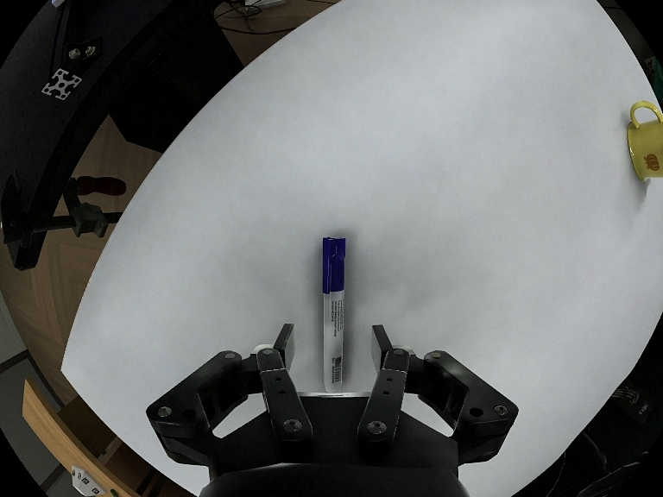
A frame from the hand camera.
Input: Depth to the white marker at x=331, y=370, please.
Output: 8 inches.
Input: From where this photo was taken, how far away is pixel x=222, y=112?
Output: 7 inches.
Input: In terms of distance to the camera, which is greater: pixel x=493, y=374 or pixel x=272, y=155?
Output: Pixel x=493, y=374.
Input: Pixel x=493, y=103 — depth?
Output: 7 inches.
